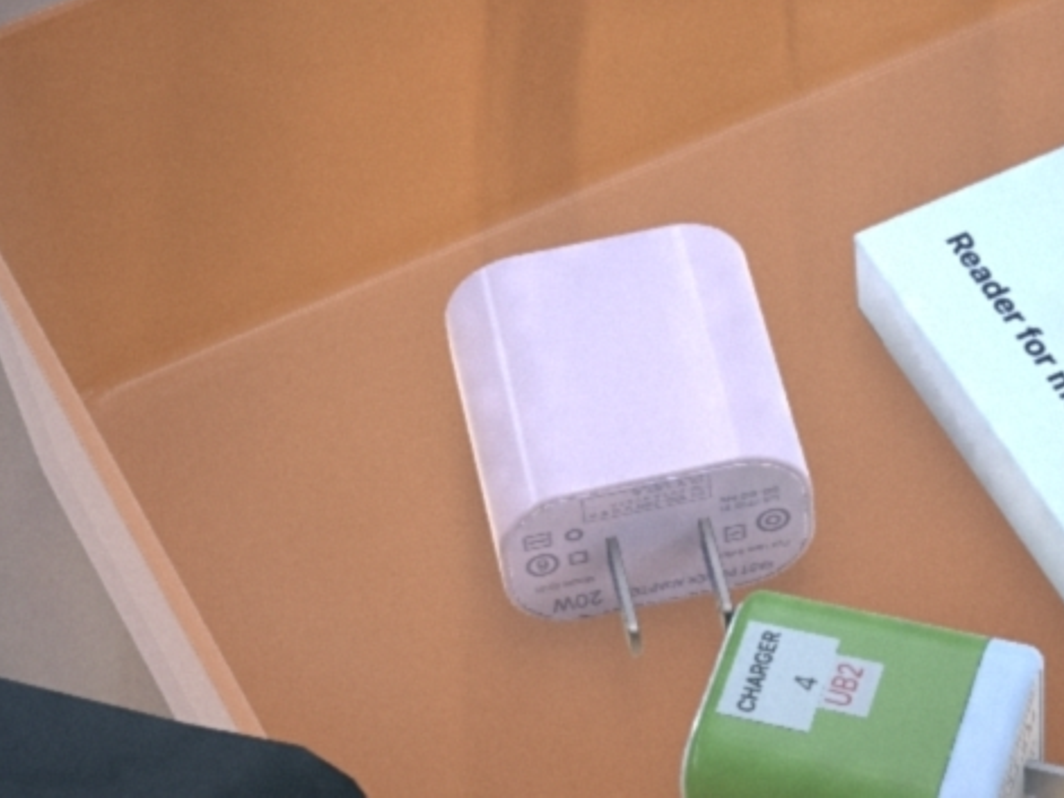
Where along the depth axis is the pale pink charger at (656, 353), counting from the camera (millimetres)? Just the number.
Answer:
565
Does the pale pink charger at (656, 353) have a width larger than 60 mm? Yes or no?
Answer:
no
